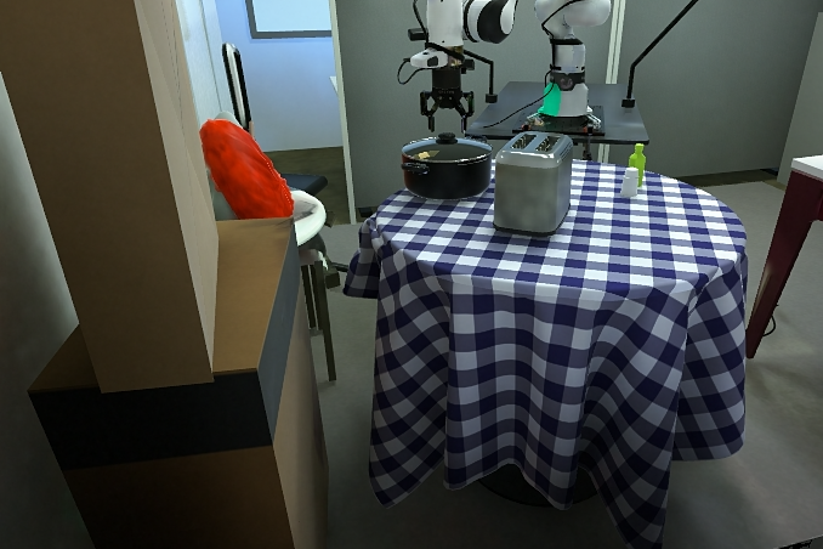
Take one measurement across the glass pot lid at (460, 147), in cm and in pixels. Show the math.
Actual size ≈ 24.3 cm
Edge pixels: (402, 147), (492, 147)
Apparent size = 492 - 402 = 90 px
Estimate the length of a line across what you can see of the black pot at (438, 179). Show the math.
Actual size ≈ 23.1 cm
Edge pixels: (404, 176), (491, 176)
Apparent size = 491 - 404 = 87 px
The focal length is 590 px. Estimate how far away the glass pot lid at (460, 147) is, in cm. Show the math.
Distance from the camera = focal length * actual size / apparent size = 590 * 24.3 / 90 = 159.3 cm
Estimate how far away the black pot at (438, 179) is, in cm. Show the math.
Distance from the camera = focal length * actual size / apparent size = 590 * 23.1 / 87 = 156.7 cm
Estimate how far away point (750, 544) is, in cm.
153.4
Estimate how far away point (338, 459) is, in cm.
180.5
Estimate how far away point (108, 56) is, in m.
0.653
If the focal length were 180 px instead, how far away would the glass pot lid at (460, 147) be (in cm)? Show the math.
Distance from the camera = focal length * actual size / apparent size = 180 * 24.3 / 90 = 48.6 cm
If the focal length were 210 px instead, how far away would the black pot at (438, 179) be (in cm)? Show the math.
Distance from the camera = focal length * actual size / apparent size = 210 * 23.1 / 87 = 55.8 cm
